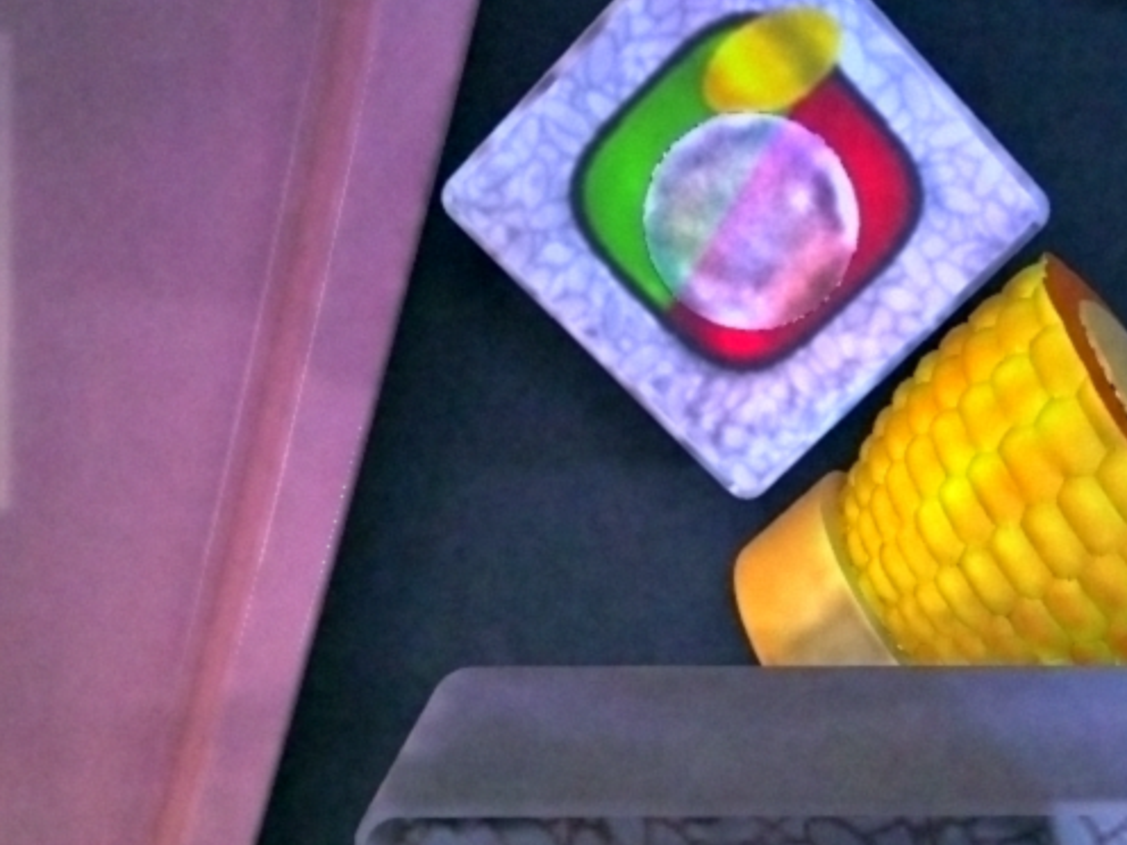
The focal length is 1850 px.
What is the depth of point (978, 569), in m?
0.149
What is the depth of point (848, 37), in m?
0.148
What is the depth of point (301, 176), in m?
0.170
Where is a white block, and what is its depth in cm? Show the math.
Location: (632, 182)
Edges: (584, 29), (908, 354)
Apparent span = sqrt((908 - 584)^2 + (354 - 29)^2) = 459 px
Real span ≈ 3.7 cm
Distance = focal length * real span / apparent span = 1850 * 3.7 / 459 = 14.9 cm
